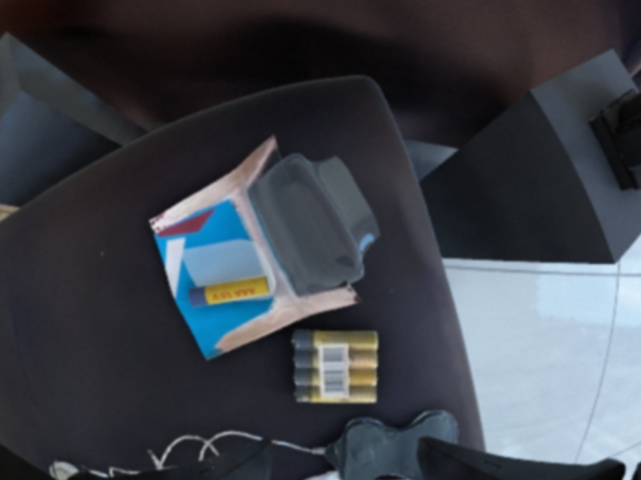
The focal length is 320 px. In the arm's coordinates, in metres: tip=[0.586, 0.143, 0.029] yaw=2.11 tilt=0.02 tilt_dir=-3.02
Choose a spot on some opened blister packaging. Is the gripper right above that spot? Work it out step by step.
Opened blister packaging: at (304, 250)
Going straight down, the gripper lands at: (341, 399)
Offset right in the image ≈ -0.017 m
Offset up in the image ≈ 0.078 m
Image right, in the arm's axes = (cos(yaw), sin(yaw)) = (cos(2.11), sin(2.11)) = (-0.513, 0.858)
Image up, in the arm's axes = (-sin(yaw), cos(yaw)) = (-0.858, -0.513)
Move = offset right * image right + offset up * image up = -0.017 * (-0.513, 0.858) + 0.078 * (-0.858, -0.513) = (-0.058, -0.055) m
Goal = tip + move = (0.586, 0.143) + (-0.058, -0.055) = (0.528, 0.088) m
Distance to move = sqrt((-0.058)^2 + (-0.055)^2) = 0.080 m
Lined up (within 0.02 m)? 0.080 >= 0.02, so no
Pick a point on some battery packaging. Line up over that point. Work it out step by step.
Battery packaging: at (211, 257)
Going straight down, the gripper lands at: (341, 399)
Offset right in the image ≈ -0.069 m
Offset up in the image ≈ 0.074 m
Image right, in the arm's axes = (cos(yaw), sin(yaw)) = (cos(2.11), sin(2.11)) = (-0.513, 0.858)
Image up, in the arm's axes = (-sin(yaw), cos(yaw)) = (-0.858, -0.513)
Move = offset right * image right + offset up * image up = -0.069 * (-0.513, 0.858) + 0.074 * (-0.858, -0.513) = (-0.028, -0.097) m
Goal = tip + move = (0.586, 0.143) + (-0.028, -0.097) = (0.558, 0.046) m
Distance to move = sqrt((-0.028)^2 + (-0.097)^2) = 0.101 m
Lined up before the move (within 0.02 m)? 0.101 >= 0.02, so no
